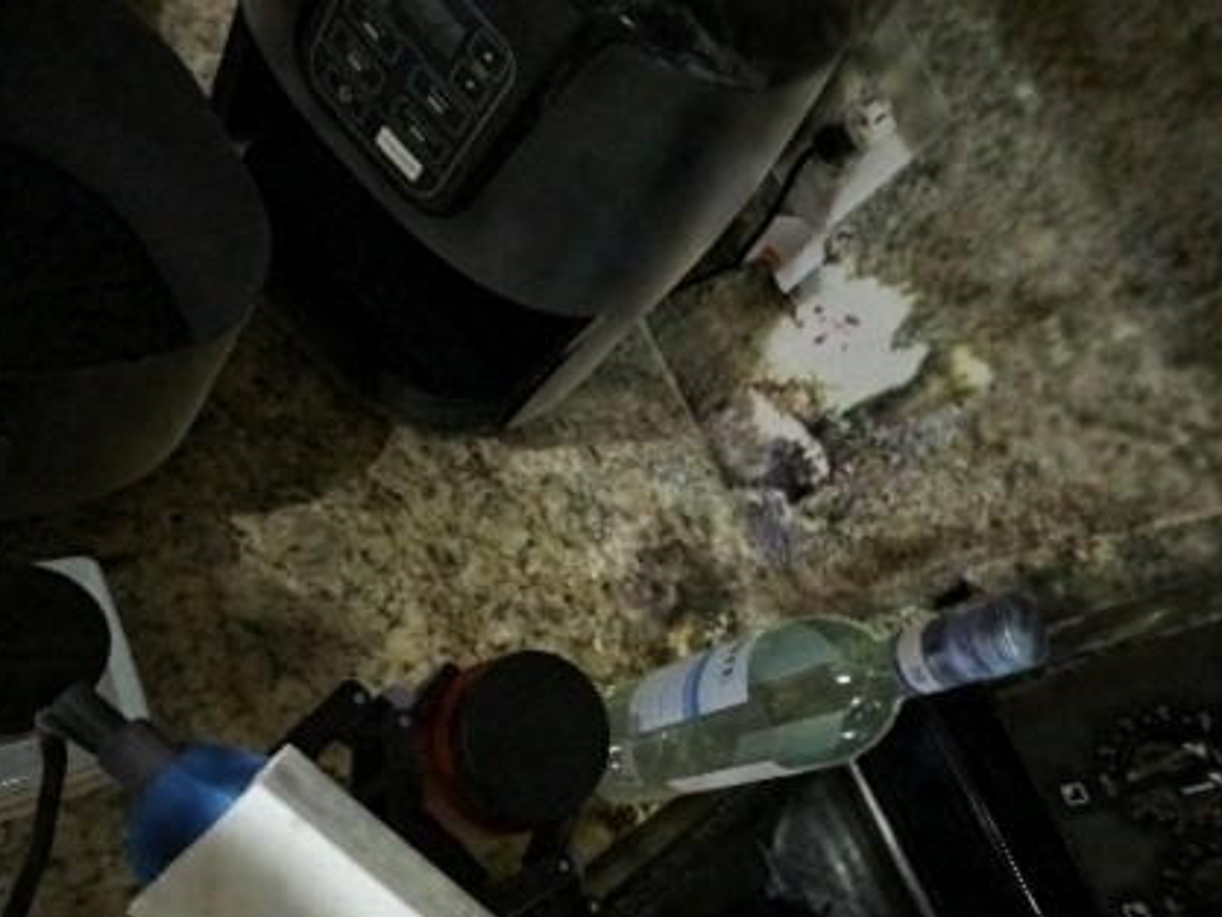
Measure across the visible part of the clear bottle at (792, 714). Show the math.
Physical size ≈ 7.1 cm
Opposite edges: (775, 624), (804, 770)
Size in pixels = √((804 - 775)² + (770 - 624)²) = 149 px
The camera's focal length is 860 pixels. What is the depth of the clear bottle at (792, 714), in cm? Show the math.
Distance from the camera = focal length × physical size / size in pixels = 860 × 7.1 / 149 = 41.0 cm
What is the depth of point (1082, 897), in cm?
53.1
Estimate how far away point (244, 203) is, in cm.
39.6
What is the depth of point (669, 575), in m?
0.645
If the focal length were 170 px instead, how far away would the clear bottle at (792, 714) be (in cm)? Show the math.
Distance from the camera = focal length × physical size / size in pixels = 170 × 7.1 / 149 = 8.1 cm
